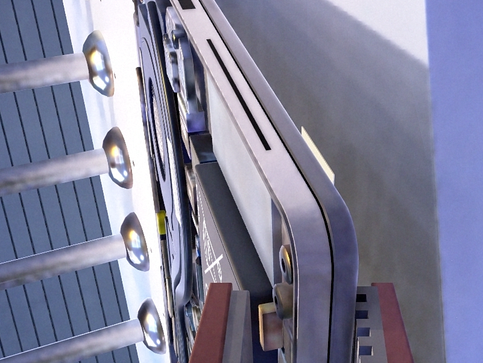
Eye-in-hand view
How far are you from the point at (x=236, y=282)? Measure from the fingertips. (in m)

0.019

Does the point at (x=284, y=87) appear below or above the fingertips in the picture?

above

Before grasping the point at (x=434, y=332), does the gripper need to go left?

no

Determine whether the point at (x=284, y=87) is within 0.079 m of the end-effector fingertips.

no

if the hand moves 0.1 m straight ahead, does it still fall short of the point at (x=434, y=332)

no

